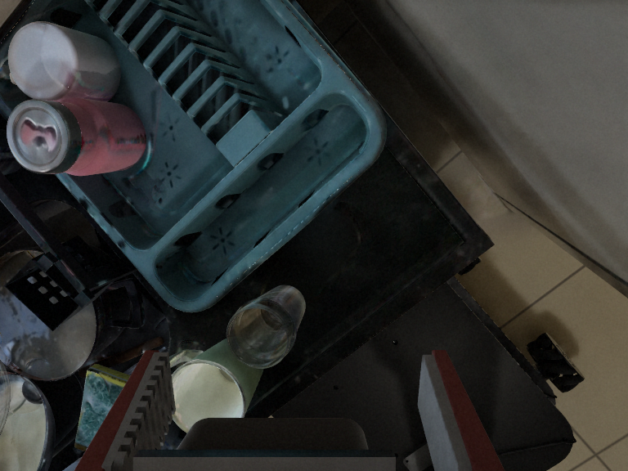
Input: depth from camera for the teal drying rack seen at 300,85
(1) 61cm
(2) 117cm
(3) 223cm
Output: (1)
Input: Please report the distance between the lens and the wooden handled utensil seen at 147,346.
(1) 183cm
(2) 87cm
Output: (2)
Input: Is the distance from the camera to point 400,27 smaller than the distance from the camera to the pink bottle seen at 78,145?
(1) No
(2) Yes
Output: (1)
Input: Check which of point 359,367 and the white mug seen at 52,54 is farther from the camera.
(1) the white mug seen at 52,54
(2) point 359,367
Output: (2)
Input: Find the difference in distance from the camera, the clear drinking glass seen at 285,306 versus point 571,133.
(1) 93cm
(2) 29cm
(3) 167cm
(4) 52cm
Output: (2)
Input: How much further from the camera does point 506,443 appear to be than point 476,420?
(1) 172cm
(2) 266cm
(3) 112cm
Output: (3)
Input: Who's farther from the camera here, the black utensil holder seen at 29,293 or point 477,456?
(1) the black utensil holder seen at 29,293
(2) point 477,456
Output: (1)
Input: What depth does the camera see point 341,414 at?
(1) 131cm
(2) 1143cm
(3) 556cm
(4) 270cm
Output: (1)
